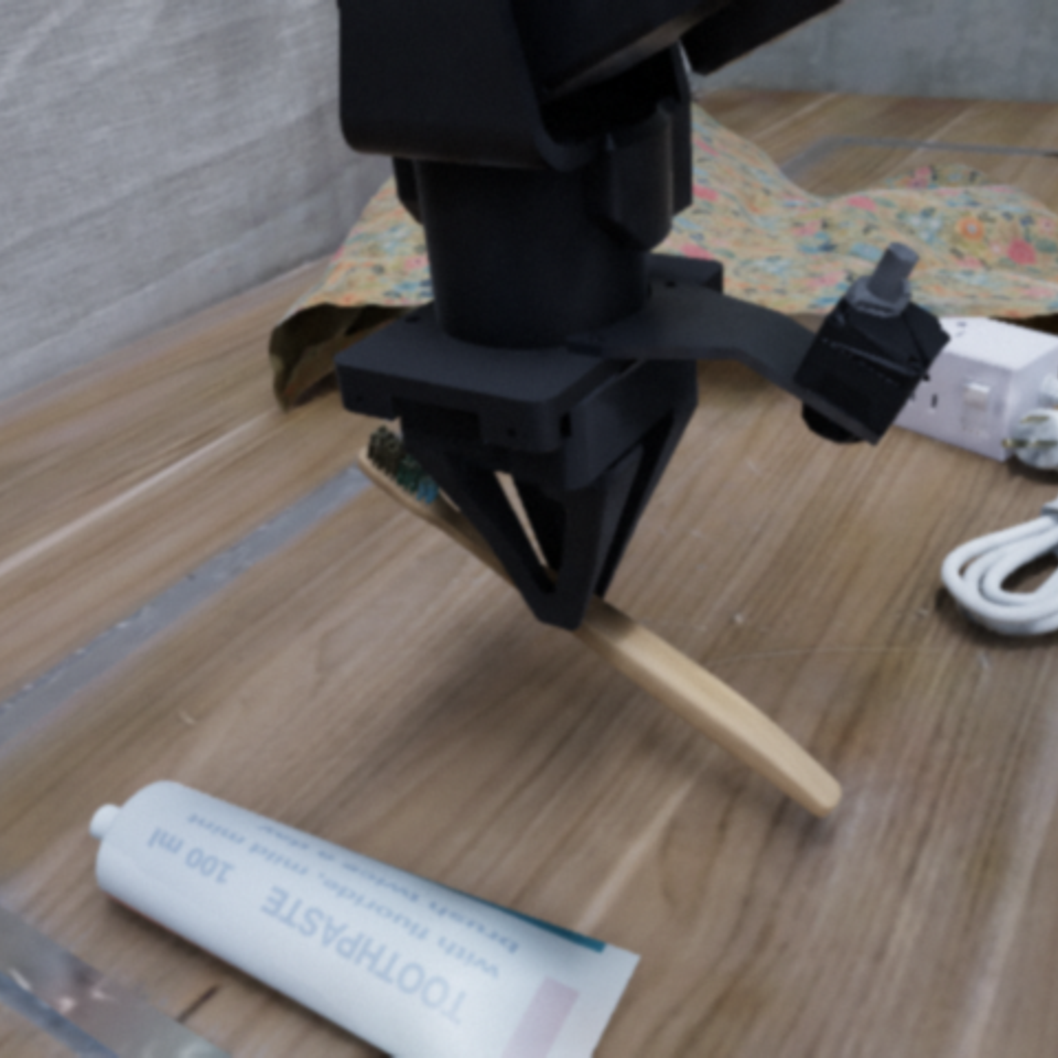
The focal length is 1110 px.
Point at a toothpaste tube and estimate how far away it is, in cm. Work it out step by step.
Pixel: (457, 964)
Edges: (99, 850), (601, 1037)
Size in pixels = sqrt((601 - 99)**2 + (1037 - 850)**2) = 536 px
Physical size ~ 15.5 cm
Distance from the camera = focal length * physical size / size in pixels = 1110 * 15.5 / 536 = 32.1 cm
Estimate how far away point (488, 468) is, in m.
0.31
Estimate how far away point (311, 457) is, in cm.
59.2
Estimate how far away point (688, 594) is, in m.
0.47
